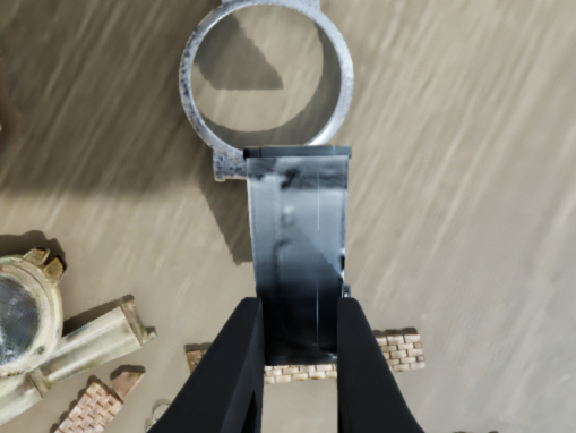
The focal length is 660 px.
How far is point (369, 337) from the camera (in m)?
0.098
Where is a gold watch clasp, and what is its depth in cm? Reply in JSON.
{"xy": [115, 340], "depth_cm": 18.5}
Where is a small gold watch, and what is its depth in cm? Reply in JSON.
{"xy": [0, 328], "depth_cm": 17.8}
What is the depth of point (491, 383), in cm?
18.8
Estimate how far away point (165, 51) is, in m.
0.189
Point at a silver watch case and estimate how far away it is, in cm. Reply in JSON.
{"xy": [235, 94], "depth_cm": 18.0}
